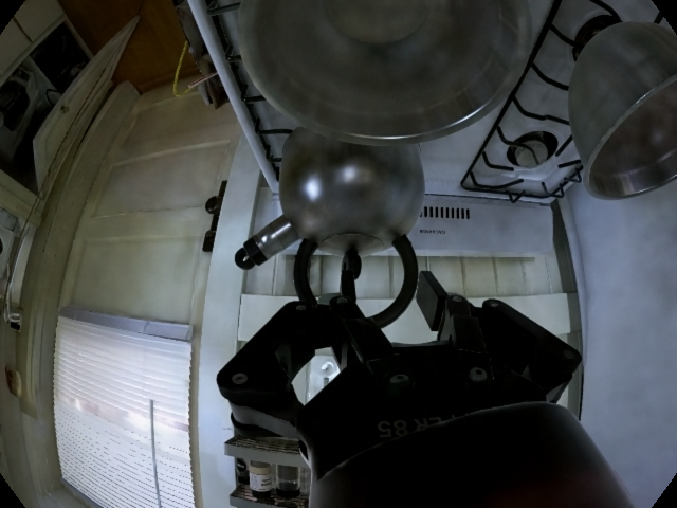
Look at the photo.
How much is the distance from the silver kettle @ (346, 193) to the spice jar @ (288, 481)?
Approximately 48.8 centimeters.

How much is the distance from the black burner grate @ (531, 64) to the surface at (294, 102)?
Approximately 26.8 centimeters.

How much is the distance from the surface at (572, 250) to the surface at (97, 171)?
Approximately 177.7 centimeters.

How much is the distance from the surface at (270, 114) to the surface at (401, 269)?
Approximately 40.0 centimeters.

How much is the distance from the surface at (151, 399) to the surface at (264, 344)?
Approximately 78.8 centimeters.

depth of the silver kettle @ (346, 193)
That's 26.3 centimeters.

